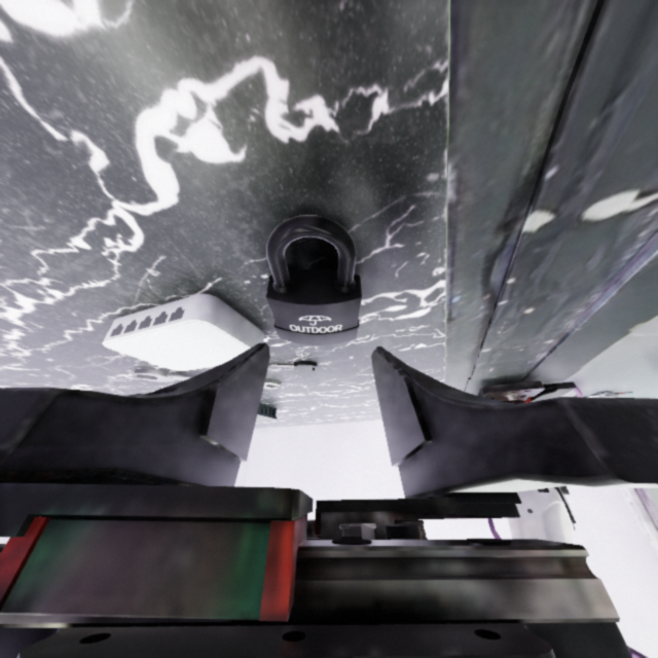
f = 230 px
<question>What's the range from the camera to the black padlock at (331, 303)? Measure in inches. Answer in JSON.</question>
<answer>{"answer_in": 4.8}</answer>
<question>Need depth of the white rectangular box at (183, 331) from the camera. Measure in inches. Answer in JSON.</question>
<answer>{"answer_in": 6.1}</answer>
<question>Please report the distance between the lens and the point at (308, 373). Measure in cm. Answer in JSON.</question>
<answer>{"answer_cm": 30.8}</answer>
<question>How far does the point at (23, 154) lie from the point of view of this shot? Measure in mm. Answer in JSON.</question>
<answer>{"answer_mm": 86}</answer>
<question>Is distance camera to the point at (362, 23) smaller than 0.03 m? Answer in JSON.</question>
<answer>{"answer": false}</answer>
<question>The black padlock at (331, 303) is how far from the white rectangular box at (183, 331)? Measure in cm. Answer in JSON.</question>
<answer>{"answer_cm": 10.6}</answer>
